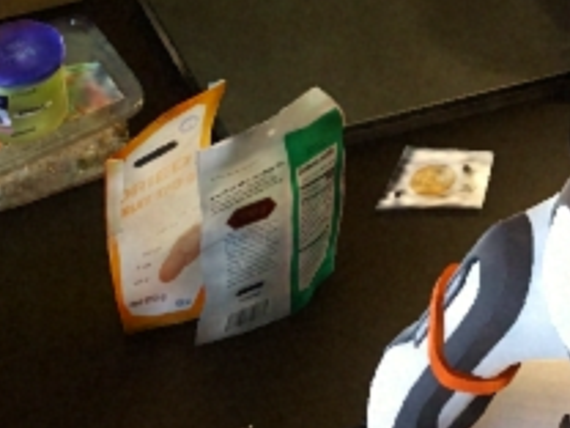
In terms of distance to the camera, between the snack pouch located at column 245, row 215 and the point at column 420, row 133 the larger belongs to the point at column 420, row 133.
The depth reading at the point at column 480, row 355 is 4.1 ft.
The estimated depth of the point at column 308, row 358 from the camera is 6.3 ft.
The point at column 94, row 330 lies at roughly 6.4 ft from the camera.
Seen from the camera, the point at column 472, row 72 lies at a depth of 7.0 ft.
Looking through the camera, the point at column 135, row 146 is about 6.0 ft away.
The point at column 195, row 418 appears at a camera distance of 6.1 ft.
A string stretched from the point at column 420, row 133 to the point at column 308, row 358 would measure 1.0 ft.
